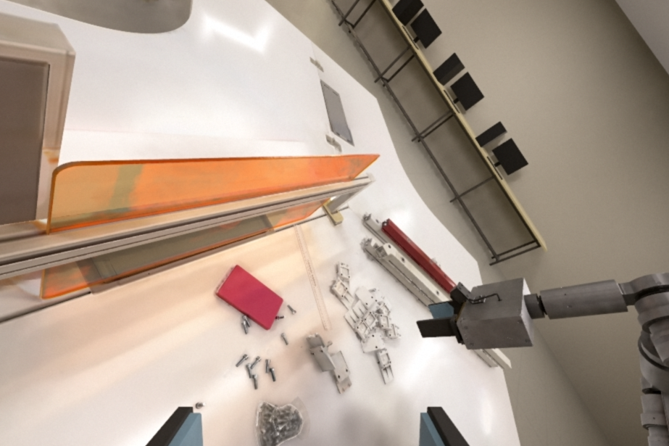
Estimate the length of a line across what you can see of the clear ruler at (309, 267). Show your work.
Actual size ≈ 30.6 cm
Edge pixels: (296, 224), (328, 330)
Size in the image = √((328 - 296)² + (330 - 224)²) = 111 px
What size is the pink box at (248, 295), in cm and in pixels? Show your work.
Actual size ≈ 13.7 cm
Edge pixels: (225, 278), (276, 315)
Size in the image = √((276 - 225)² + (315 - 278)²) = 63 px
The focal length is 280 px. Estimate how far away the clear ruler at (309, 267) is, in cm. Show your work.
Distance from the camera = focal length × actual size / size in the image = 280 × 30.6 / 111 = 77.2 cm
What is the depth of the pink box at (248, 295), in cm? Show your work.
Distance from the camera = focal length × actual size / size in the image = 280 × 13.7 / 63 = 60.9 cm
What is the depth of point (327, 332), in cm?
71.0
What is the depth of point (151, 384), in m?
0.43
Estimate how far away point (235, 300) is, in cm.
56.6
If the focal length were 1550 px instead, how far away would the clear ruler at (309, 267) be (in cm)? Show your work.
Distance from the camera = focal length × actual size / size in the image = 1550 × 30.6 / 111 = 427.3 cm
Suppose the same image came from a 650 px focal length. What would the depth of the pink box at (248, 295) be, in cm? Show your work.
Distance from the camera = focal length × actual size / size in the image = 650 × 13.7 / 63 = 141.3 cm
